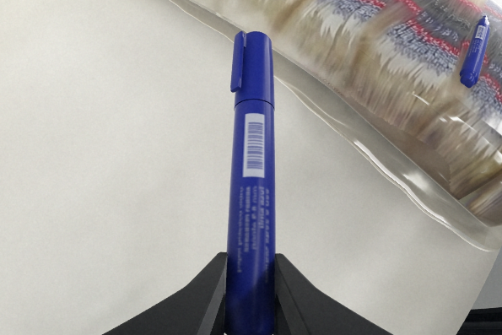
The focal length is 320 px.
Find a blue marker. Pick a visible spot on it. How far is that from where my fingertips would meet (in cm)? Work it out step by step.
Where the fingertips would meet: at (250, 266), depth ~ 10.6 cm
Blue marker: at (253, 328), depth ~ 8.5 cm
Forward = object depth - fingertip depth = 8.5 - 10.6 = -2.1 cm
Right of the fingertips ~ 0.1 cm
Down from the fingertips ~ 1.2 cm
Total distance = sqrt(forward**2 + right**2 + down**2) = sqrt((-2.1)**2 + 0.1**2 + 1.2**2) = 2.4 cm
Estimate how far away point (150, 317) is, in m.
0.052
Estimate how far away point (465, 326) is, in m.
0.447
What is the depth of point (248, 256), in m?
0.096
